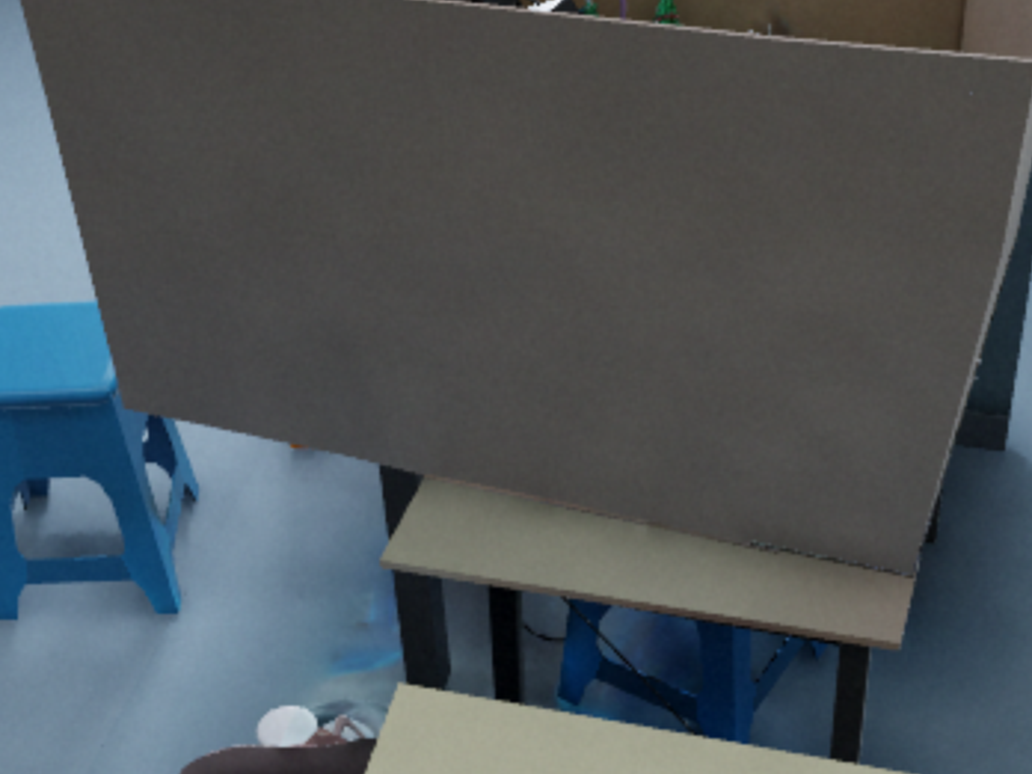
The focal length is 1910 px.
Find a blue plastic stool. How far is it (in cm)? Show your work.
Pixel: (13, 384)
Opposite edges: (58, 303), (100, 580)
Size in the image = sqrt((100 - 58)^2 + (580 - 303)^2) = 280 px
True size: about 46.5 cm
Depth = focal length * true size / size in the image = 1910 * 46.5 / 280 = 317.2 cm
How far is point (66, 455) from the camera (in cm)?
304.4
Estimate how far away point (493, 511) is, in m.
2.302
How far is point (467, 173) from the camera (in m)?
2.032
